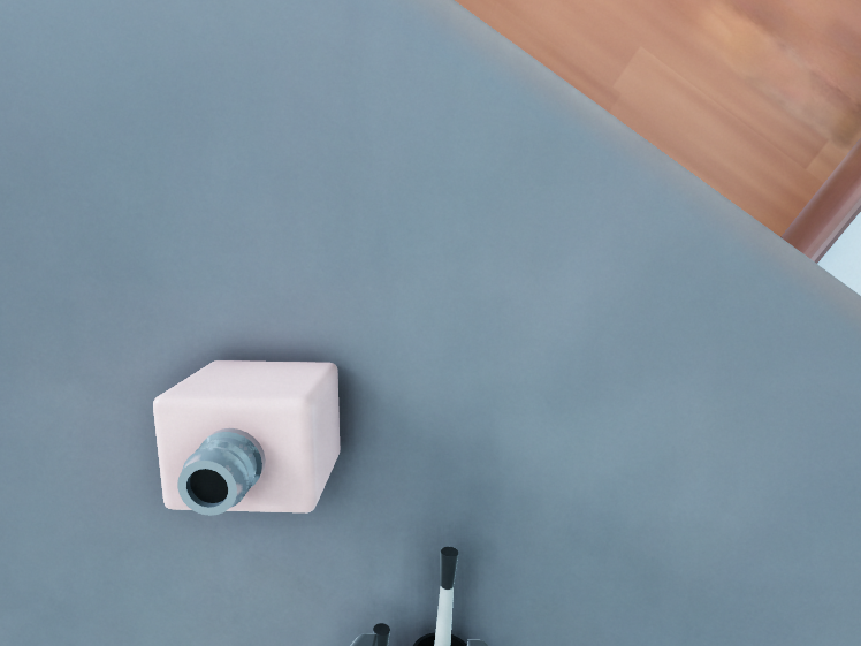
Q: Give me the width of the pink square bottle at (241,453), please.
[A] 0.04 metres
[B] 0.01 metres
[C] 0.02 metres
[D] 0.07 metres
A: [A] 0.04 metres
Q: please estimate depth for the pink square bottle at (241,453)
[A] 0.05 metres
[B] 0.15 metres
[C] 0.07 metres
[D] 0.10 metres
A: [D] 0.10 metres
